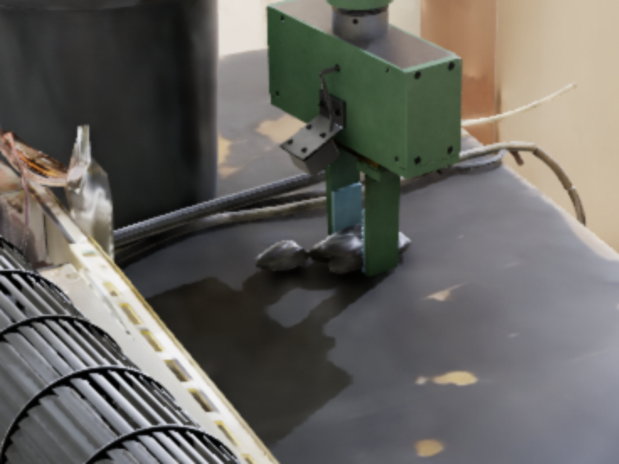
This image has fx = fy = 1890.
Which one is more in the foreground, pixel (x=226, y=47) or pixel (x=340, y=172)? Use a full sentence.
Looking at pixel (x=226, y=47) and pixel (x=340, y=172), what sits nearer the lens is pixel (x=340, y=172).
Is pixel (x=480, y=422) nearer the camera than pixel (x=446, y=256), or is it the reverse? Use a full sentence.
From the camera's viewpoint, the closer of pixel (x=480, y=422) and pixel (x=446, y=256) is pixel (x=480, y=422).
What's the depth to pixel (x=234, y=321), in meters? No need to be exact. Use a full sentence.
The camera's distance to pixel (x=234, y=321) comes out to 1.2m.
